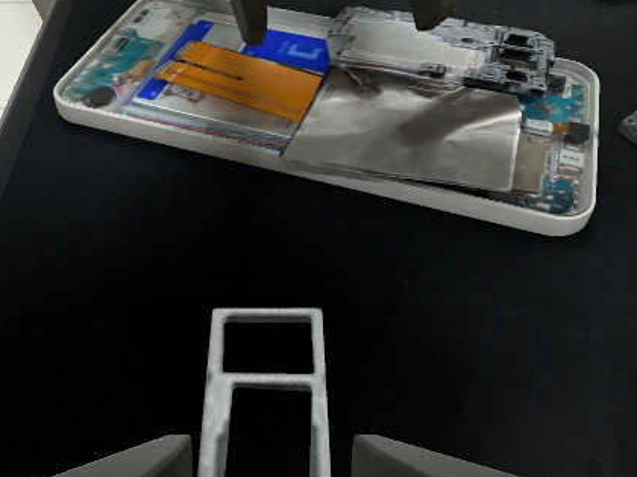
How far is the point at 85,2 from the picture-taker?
0.846 ft

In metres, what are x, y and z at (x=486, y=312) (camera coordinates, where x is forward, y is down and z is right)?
(0.173, 0.018, 0.040)

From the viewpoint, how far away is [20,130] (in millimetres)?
209

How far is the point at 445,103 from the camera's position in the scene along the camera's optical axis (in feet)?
0.663

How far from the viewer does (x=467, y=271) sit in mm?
181

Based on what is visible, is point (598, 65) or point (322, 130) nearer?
point (322, 130)

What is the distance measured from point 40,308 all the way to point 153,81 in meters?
0.087

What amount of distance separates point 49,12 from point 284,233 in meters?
0.155

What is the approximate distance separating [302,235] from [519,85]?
0.268 ft

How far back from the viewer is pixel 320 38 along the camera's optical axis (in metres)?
0.239

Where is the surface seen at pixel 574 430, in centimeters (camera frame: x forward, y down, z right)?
(15.4, 4.1, 5.3)

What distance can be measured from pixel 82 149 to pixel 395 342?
111 millimetres

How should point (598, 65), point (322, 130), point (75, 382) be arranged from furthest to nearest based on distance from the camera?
1. point (598, 65)
2. point (322, 130)
3. point (75, 382)

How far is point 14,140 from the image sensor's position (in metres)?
0.207

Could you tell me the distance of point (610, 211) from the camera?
0.200 metres

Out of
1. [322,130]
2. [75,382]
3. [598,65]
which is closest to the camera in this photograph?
[75,382]

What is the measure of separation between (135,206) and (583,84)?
14.8 cm

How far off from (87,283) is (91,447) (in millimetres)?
44

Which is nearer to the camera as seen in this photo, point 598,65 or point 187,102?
point 187,102

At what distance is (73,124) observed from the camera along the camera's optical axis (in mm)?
212

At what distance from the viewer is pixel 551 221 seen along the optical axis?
0.186 meters

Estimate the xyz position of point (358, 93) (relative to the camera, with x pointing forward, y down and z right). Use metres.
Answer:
(0.207, -0.044, 0.011)
